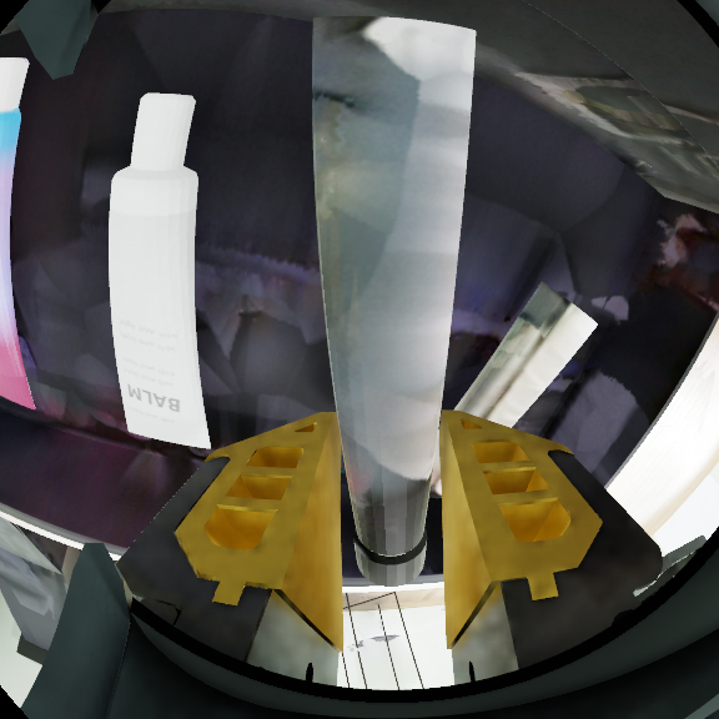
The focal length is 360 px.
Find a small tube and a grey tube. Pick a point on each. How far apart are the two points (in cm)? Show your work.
Small tube: pixel (537, 332), depth: about 12.8 cm
Grey tube: pixel (415, 184), depth: about 6.5 cm
Gap in the image plane: about 5.2 cm
Depth gap = 12.8 - 6.5 = 6.3 cm
Straight-line distance = sqrt(gap in the image plane^2 + depth gap^2) = sqrt(5.2^2 + 6.3^2) = 8.2 cm
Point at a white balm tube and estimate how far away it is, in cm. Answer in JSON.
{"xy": [165, 272], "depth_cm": 8.9}
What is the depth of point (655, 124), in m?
0.074
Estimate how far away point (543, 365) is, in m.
0.131
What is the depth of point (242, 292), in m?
0.116
